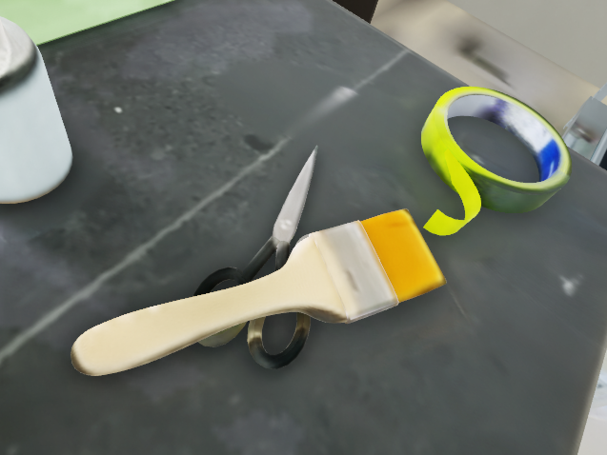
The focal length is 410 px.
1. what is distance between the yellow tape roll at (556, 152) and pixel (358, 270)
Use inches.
Close to 7 in.
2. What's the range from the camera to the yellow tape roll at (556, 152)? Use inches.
It's roughly 11 in from the lens.
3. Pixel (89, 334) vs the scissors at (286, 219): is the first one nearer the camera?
yes
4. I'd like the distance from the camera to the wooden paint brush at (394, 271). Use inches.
About 8 in from the camera.
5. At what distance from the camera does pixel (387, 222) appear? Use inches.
That's 8 in.
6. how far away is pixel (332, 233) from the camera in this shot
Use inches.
It's 8 in away.
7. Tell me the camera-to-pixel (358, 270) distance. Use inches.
Close to 7 in.
